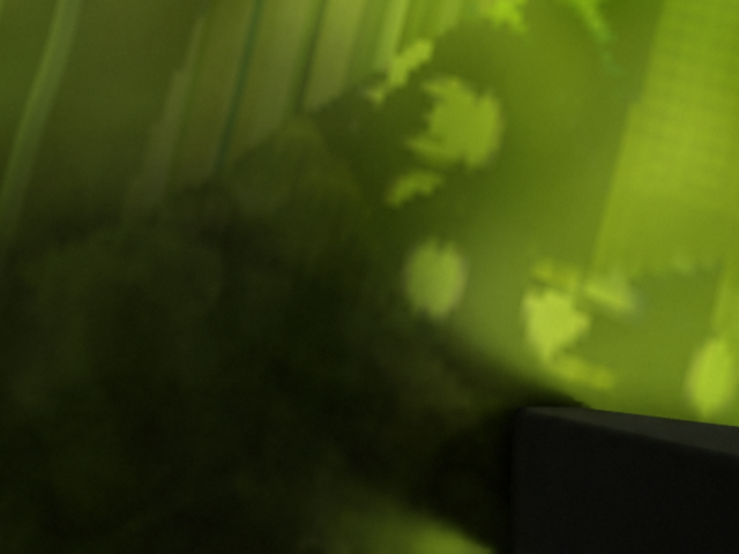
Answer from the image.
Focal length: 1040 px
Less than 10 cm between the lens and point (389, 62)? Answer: Yes
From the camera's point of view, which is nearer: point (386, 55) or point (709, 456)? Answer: point (709, 456)
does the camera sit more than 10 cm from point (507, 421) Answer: No
